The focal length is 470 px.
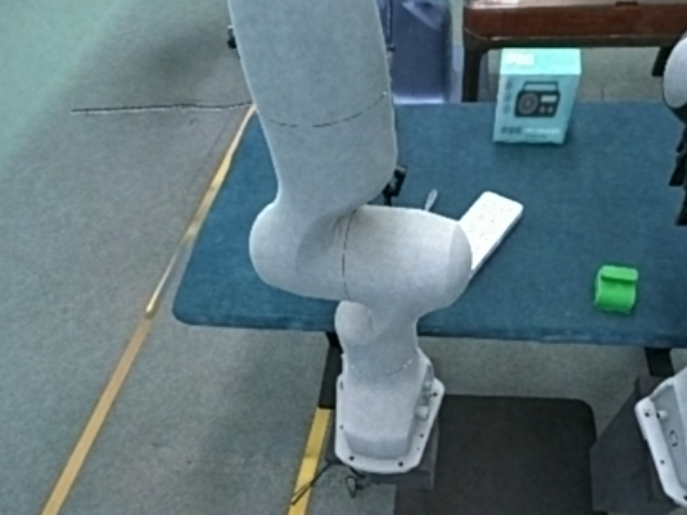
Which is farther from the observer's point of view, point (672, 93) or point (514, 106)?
point (514, 106)

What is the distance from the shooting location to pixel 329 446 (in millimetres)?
728

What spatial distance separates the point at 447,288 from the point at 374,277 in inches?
3.04

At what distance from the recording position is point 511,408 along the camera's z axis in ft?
4.185

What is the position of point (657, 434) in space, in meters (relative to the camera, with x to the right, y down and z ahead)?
(0.490, 0.279, 0.625)

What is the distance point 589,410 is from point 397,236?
1.096 m

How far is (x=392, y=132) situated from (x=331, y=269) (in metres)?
0.154

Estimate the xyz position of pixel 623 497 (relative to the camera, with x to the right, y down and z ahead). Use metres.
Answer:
(0.564, 0.484, 0.788)

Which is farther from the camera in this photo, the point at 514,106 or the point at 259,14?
the point at 514,106

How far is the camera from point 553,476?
1118 millimetres

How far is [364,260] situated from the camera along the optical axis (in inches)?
19.54

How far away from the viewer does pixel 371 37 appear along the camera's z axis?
367 mm

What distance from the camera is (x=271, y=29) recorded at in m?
0.347

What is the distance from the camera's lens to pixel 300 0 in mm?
335

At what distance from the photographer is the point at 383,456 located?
68.4cm

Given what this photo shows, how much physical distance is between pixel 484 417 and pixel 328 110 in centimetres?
115.8
